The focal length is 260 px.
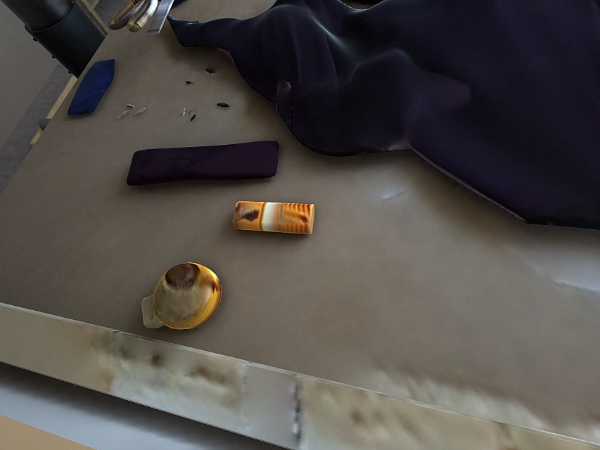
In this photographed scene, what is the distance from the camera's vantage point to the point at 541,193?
0.876 ft

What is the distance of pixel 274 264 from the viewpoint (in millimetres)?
310

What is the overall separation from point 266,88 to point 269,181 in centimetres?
15.3

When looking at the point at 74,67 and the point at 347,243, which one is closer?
the point at 347,243

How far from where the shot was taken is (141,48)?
525 mm

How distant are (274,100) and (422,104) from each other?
203 mm

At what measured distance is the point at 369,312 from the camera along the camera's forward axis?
0.275 metres

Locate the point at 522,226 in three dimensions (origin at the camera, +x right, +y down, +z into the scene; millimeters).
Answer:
(242, 1, 285)

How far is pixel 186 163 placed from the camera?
35.4 centimetres

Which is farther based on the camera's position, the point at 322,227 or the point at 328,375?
the point at 322,227

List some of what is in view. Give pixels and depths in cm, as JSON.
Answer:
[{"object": "orange patterned block", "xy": [288, 215], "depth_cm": 30.7}, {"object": "tape measure", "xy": [176, 300], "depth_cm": 27.4}]

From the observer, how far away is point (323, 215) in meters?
0.324

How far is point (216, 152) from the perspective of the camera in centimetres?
36.0

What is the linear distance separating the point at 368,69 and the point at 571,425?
423 mm

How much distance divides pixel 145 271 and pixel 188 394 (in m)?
0.159

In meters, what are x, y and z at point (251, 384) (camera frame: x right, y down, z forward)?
(-0.049, 0.159, 0.254)

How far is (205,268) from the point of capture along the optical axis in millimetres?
292

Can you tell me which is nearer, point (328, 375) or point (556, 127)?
point (328, 375)
